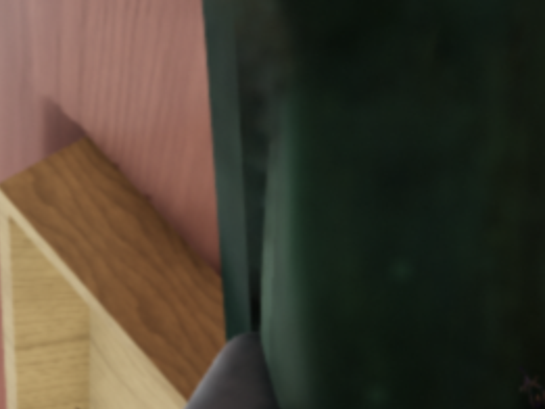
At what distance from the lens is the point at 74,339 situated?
0.753m

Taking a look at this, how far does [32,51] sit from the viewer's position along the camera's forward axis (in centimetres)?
68.1

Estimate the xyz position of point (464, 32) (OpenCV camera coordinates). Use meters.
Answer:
(0.008, -0.007, 0.082)

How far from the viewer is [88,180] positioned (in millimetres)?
663

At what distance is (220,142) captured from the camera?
88mm

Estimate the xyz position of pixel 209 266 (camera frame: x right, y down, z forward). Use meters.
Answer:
(-0.021, 0.021, 0.646)

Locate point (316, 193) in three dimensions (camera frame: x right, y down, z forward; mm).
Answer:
(2, 0, 79)

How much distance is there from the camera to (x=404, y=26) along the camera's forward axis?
8.1cm

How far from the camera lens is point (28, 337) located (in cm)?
72.8

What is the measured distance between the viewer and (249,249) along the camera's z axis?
0.091 meters

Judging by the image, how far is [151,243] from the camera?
0.648 meters

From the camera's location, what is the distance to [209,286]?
2.096ft
